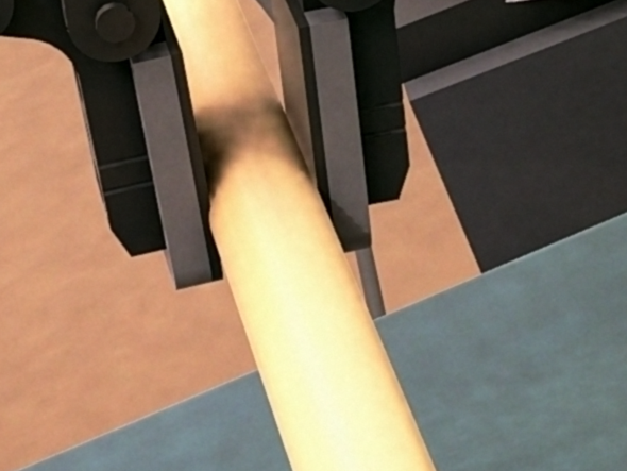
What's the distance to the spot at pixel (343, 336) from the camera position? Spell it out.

three hundred thirty-eight millimetres

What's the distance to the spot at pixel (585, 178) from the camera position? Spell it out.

seven hundred seventy-one millimetres

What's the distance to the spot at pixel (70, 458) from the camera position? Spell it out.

six hundred seventy-five millimetres

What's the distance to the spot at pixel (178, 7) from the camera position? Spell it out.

four hundred fifteen millimetres

